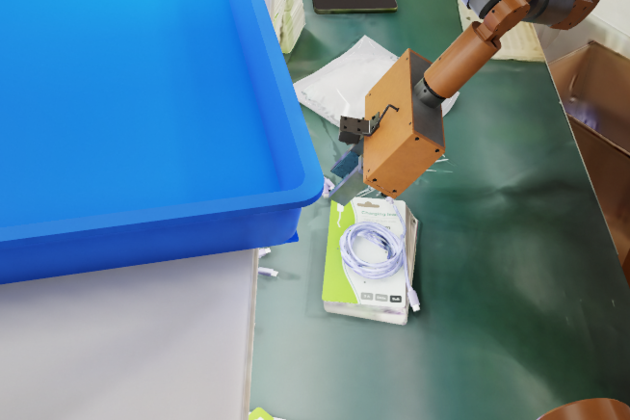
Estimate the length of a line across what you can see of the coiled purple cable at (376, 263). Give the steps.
Actual span ≈ 7.3 cm
Edge pixels: (350, 268), (406, 258)
Apparent span = sqrt((406 - 350)^2 + (268 - 258)^2) = 57 px
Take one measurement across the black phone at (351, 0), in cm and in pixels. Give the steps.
Actual span ≈ 15.7 cm
Edge pixels: (312, 0), (395, 0)
Apparent span = 395 - 312 = 83 px
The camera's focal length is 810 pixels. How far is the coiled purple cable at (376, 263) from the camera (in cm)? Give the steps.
Depth = focal length * actual span / apparent span = 810 * 7.3 / 57 = 103.7 cm
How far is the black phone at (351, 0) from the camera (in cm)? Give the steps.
Depth = focal length * actual span / apparent span = 810 * 15.7 / 83 = 153.2 cm
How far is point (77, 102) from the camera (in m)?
0.58
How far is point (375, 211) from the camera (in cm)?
107.7
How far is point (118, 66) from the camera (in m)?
0.61
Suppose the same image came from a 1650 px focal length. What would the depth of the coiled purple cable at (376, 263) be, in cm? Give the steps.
Depth = focal length * actual span / apparent span = 1650 * 7.3 / 57 = 211.3 cm
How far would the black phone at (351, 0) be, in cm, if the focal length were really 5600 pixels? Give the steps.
Depth = focal length * actual span / apparent span = 5600 * 15.7 / 83 = 1059.3 cm
